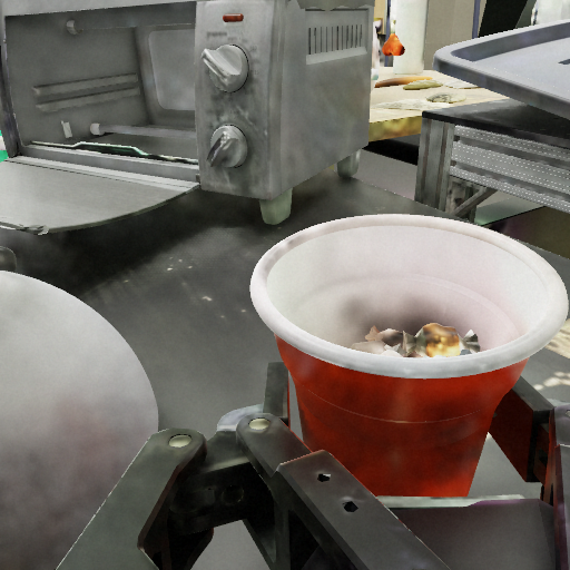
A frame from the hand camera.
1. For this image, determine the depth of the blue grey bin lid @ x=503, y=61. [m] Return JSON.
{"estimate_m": 0.454}
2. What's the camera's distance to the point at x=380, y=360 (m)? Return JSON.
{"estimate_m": 0.096}
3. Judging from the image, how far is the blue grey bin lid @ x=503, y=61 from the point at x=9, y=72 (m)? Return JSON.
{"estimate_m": 0.537}
